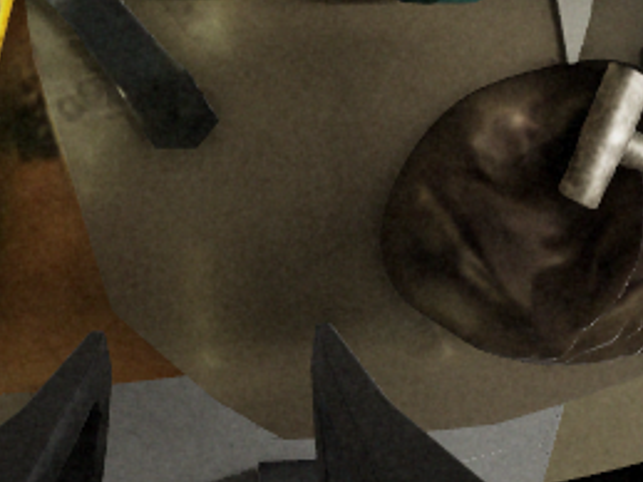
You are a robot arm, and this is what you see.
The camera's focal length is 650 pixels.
Query: Camera-to-hammer near <604, 142> range? Answer in inches. Leave out the unit.
Result: 10.3
Query: So how far away from us is the spot at <433, 147> in this picture? Answer in inches. Leave out the unit.
Result: 11.3
Query: Where along the depth axis is the spot at <599, 18>, counting from the camera? Answer in inches. Leave out the unit.
Result: 11.1
Query: How far away from the viewer does the spot at <616, 177> sit? Answer in inches. Leave out the unit.
Result: 11.1
Query: The spot at <338, 78> vs the spot at <31, 443>, which is nearer the lens?
Result: spot at <31, 443>
Query: How far away from the viewer does the spot at <530, 443> sit? Answer in inches. Leave out the unit.
Result: 25.6
